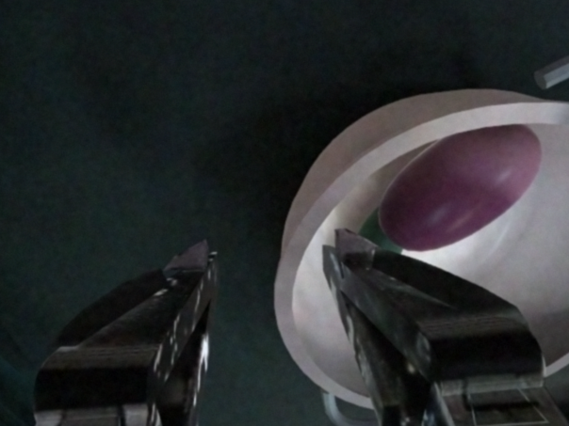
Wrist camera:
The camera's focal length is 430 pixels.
Is the gap between the camera and the surface at <560, 152> smaller than 30 cm? Write 1 for yes and 0 for no.

1

How much distance separates the camera from the surface at <530, 384>? No need to be exact.

8 cm

Which of these two is further from the camera: the surface at <567, 303>, the surface at <509, 146>?

the surface at <567, 303>

Does the surface at <404, 124> lie beyond 15 cm of the camera? Write 1 for yes and 0 for no.

0

What's nearer the camera in this picture, the surface at <567, 273> or the surface at <467, 414>?

the surface at <467, 414>

